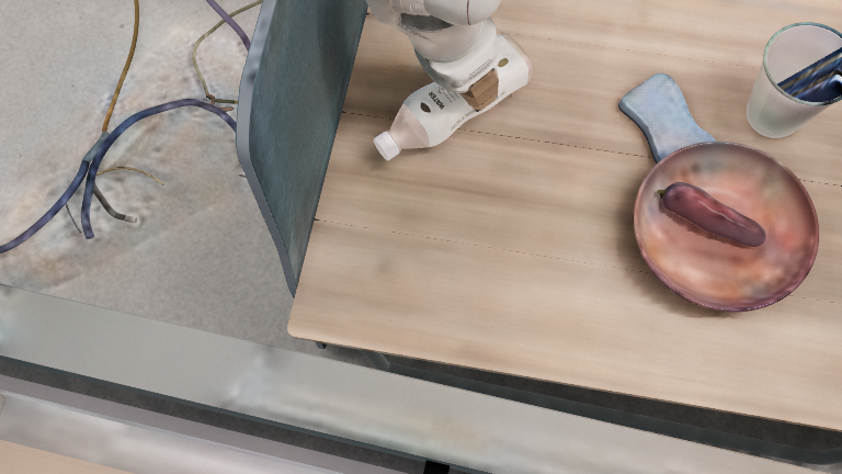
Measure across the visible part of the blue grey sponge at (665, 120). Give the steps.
Physical size ~ 6.3 cm
Endpoints: (644, 134), (687, 106)
Size in pixels = sqrt((687 - 644)**2 + (134 - 106)**2) = 51 px
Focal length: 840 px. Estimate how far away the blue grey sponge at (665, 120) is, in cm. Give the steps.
Distance from the camera = focal length * physical size / size in pixels = 840 * 6.3 / 51 = 103.8 cm
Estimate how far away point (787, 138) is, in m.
1.036
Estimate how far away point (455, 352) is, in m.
0.973
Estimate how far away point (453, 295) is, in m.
0.995
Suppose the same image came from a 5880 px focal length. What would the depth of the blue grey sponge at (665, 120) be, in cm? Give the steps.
Distance from the camera = focal length * physical size / size in pixels = 5880 * 6.3 / 51 = 726.4 cm
